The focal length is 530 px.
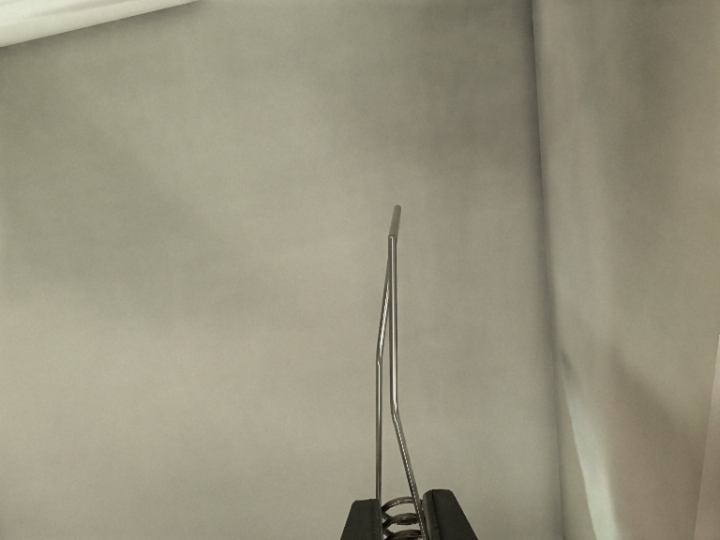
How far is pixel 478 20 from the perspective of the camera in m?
0.101

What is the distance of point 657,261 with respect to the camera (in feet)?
0.261

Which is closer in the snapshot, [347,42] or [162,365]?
[347,42]

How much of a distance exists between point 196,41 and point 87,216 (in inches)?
1.76

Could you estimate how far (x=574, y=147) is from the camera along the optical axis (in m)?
0.097

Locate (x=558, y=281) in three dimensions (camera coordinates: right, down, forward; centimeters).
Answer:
(4.5, 0.3, 12.1)

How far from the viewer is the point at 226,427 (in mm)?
145

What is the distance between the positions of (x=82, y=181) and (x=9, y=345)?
0.049 m

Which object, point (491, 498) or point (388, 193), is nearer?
point (388, 193)

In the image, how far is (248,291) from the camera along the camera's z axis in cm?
12.6

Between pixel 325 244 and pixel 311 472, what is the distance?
0.240 ft

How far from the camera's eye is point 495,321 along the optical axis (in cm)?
13.2

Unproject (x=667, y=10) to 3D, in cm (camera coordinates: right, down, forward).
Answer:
(3.7, -3.1, 6.4)

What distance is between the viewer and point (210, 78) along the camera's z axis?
10.3cm

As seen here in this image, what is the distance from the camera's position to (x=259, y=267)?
0.403 feet

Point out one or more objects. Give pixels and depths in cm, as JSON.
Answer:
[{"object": "steel spring", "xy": [397, 518], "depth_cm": 9.1}]

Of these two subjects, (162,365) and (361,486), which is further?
(361,486)

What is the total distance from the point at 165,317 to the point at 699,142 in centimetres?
11.2
